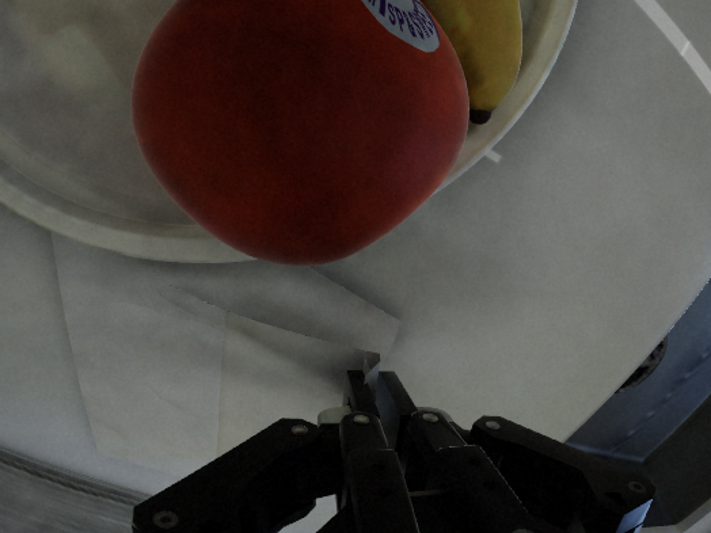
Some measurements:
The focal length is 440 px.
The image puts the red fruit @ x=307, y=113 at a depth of 7.0 centimeters.
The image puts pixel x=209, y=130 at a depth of 7.1 centimeters.
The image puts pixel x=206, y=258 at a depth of 13.6 centimeters.
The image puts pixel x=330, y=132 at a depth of 7.2 centimeters.
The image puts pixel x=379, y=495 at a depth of 7.9 centimeters.
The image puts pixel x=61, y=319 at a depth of 16.4 centimeters.
